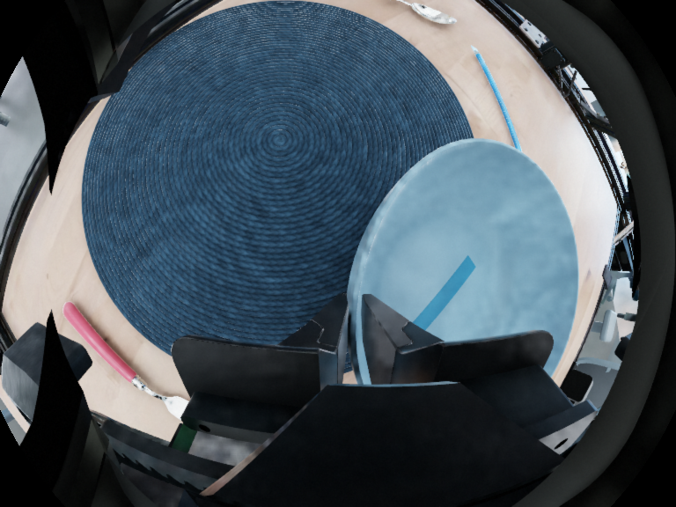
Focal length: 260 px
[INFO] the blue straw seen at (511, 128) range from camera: 9.0 inches
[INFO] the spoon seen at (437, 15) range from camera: 8.4 inches
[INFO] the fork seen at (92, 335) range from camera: 5.4 inches
